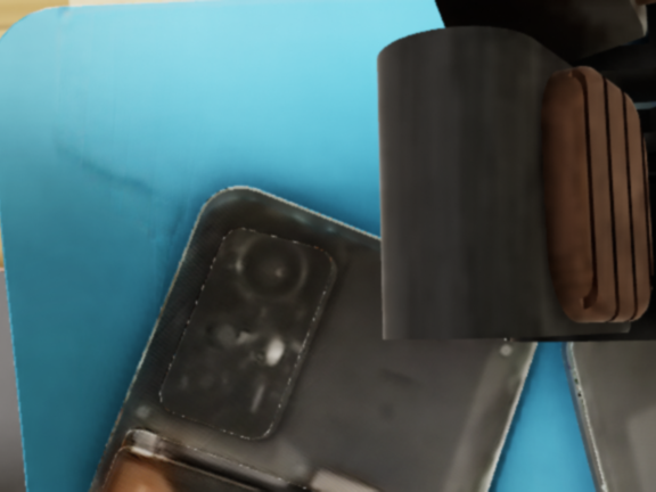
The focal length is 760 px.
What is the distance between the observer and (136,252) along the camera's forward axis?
0.522ft

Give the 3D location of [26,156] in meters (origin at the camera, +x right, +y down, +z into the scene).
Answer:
(-0.061, -0.018, 0.159)

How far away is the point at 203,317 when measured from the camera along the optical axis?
0.15 m

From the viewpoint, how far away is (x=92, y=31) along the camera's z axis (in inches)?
6.38

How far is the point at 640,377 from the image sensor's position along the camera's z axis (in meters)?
0.16

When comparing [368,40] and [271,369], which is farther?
[368,40]

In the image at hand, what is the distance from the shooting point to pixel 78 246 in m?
0.16

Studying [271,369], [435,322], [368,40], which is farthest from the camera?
[368,40]

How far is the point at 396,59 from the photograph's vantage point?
0.05m

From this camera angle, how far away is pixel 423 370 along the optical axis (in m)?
0.15

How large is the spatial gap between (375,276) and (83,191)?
62 mm

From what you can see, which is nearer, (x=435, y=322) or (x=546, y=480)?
(x=435, y=322)

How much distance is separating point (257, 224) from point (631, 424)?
9.2 centimetres

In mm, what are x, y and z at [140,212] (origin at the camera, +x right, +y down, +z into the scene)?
(-39, -7, 160)

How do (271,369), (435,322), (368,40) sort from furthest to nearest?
(368,40) → (271,369) → (435,322)

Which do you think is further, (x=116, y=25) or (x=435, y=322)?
(x=116, y=25)

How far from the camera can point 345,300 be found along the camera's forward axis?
0.500 ft

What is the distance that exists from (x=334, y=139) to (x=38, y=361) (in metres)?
0.08

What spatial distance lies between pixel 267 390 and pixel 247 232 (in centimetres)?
3.0

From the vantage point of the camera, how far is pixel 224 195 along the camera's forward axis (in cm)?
15.1

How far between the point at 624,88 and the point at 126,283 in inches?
4.46

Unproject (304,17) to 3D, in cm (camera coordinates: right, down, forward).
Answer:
(-0.5, -5.0, 16.7)

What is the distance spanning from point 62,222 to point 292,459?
6.7 cm
